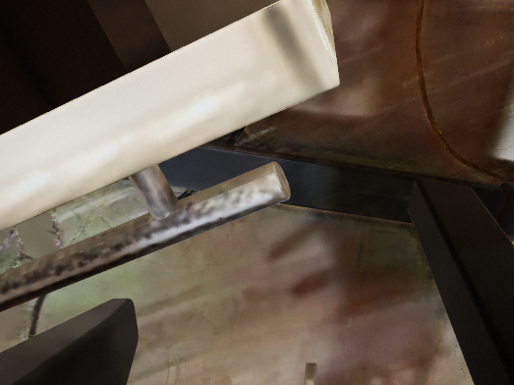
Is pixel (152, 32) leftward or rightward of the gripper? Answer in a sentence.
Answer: Aligning the TCP with pixel (152, 32) requires a shift to the left.
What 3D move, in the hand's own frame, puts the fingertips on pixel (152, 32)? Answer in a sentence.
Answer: Measured from the fingertips in gripper coordinates, pixel (152, 32) lies 3.9 cm to the left, 5.8 cm up and 2.8 cm forward.
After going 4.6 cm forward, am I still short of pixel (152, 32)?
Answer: Nope.
